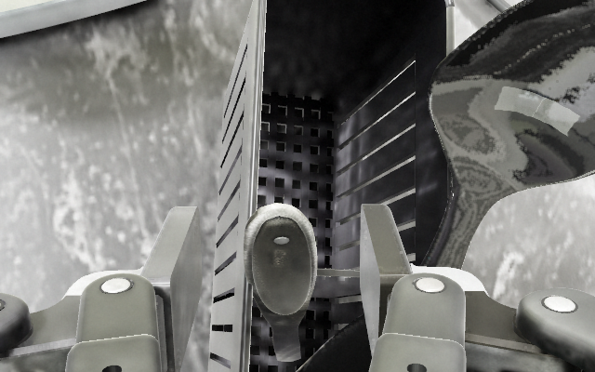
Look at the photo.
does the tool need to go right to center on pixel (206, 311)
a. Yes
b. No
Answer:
b
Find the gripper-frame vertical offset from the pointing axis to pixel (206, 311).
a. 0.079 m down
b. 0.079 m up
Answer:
a
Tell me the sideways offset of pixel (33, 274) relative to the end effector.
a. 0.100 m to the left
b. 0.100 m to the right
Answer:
a
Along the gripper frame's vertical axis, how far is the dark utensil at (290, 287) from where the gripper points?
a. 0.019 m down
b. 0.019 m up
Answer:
a
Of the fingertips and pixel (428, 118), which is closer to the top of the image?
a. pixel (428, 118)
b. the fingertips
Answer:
a
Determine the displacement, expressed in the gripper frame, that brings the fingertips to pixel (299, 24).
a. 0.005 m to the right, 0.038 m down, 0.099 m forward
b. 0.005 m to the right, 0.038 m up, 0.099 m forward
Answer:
b
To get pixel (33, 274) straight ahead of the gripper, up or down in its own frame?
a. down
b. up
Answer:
a
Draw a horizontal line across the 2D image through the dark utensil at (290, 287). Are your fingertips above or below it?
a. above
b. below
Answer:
a
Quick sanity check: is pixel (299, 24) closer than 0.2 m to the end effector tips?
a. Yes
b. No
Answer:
a
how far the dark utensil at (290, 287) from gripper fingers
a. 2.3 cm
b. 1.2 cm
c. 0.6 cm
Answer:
a
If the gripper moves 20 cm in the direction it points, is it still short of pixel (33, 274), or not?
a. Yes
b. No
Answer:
b
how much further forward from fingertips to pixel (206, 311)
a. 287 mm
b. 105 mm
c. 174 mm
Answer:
b
